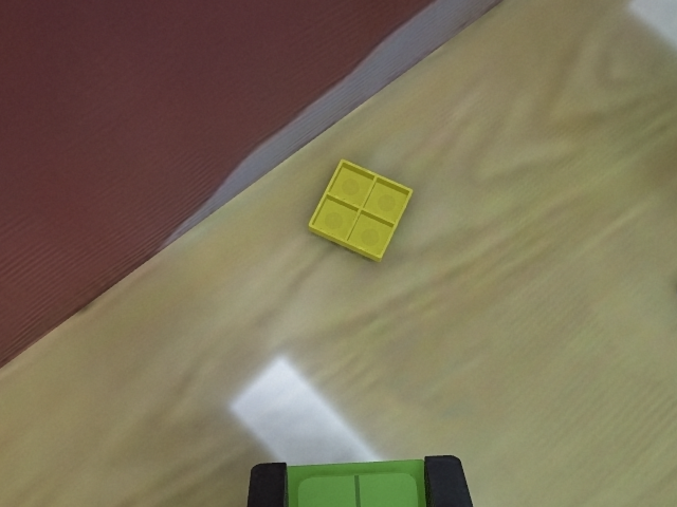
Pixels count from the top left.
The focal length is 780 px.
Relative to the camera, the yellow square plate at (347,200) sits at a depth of 312 millimetres.
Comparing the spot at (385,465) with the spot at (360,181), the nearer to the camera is the spot at (385,465).
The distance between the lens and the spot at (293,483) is 173 millimetres.
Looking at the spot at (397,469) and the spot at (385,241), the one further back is the spot at (385,241).
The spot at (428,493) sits 166 millimetres from the camera.
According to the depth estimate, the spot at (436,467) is 168 millimetres from the camera.
